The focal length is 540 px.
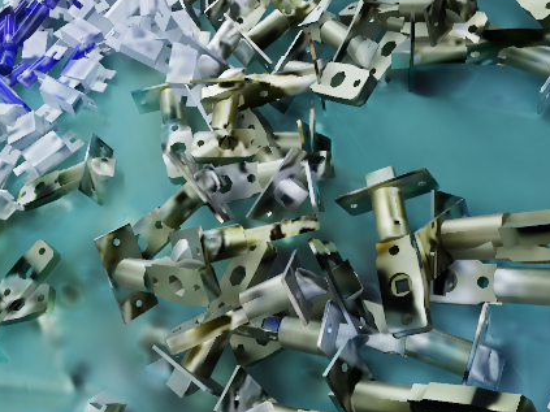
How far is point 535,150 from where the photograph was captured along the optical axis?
1.137 ft

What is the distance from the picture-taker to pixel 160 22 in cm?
44.9

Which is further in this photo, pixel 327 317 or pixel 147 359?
pixel 147 359

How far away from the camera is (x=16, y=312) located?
0.410m

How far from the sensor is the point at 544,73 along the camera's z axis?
1.140ft

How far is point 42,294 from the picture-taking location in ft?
1.356

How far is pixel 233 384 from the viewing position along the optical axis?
11.50 inches

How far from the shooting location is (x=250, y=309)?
304 mm

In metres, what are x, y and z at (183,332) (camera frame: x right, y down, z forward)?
(-0.052, 0.071, 0.311)

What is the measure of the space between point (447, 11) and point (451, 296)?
7.09 inches

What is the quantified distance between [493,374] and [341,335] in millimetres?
78

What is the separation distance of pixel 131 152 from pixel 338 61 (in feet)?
0.627

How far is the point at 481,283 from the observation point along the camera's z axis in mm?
308

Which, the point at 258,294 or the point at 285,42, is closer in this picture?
the point at 258,294

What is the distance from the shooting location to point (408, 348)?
0.995 ft

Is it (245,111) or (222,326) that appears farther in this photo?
(245,111)

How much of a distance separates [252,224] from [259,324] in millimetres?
92

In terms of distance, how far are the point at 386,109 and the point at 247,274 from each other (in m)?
0.163

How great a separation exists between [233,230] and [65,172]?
19.6cm

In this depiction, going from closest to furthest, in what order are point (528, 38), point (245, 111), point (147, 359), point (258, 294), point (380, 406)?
point (380, 406)
point (258, 294)
point (528, 38)
point (147, 359)
point (245, 111)

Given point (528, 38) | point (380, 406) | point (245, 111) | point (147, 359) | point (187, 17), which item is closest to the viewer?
point (380, 406)

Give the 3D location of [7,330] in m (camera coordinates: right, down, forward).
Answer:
(-0.212, 0.098, 0.423)

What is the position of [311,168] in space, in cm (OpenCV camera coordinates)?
(2.3, -2.4, 34.7)
